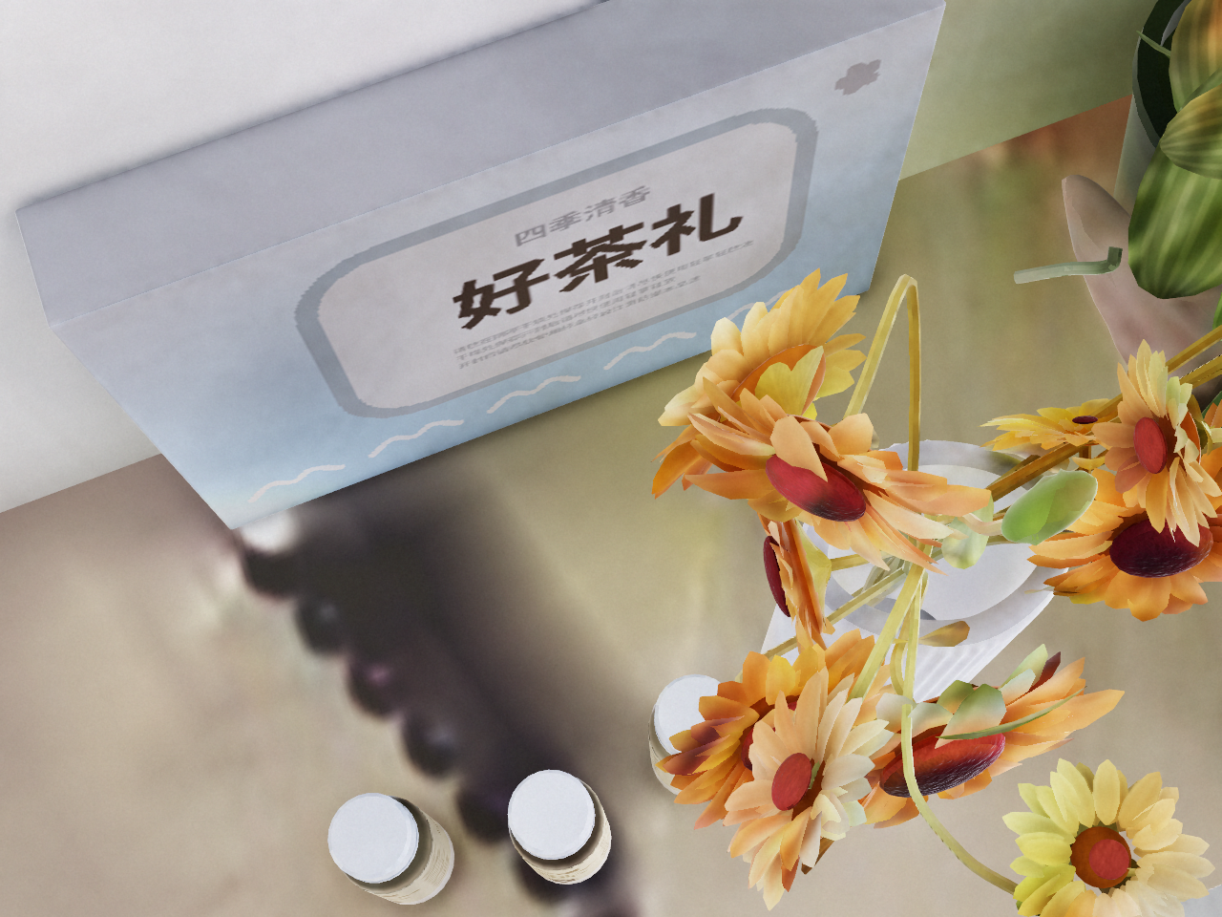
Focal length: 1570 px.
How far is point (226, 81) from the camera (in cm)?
54.0
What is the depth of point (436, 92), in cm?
56.5
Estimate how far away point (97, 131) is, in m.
0.538
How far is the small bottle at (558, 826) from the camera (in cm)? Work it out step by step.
True span ~ 3.8 cm
Edges: (515, 848), (601, 805)
Span in pixels = sqrt((601 - 515)**2 + (848 - 805)**2) = 96 px
Depth = focal length * true span / span in pixels = 1570 * 3.8 / 96 = 62.1 cm
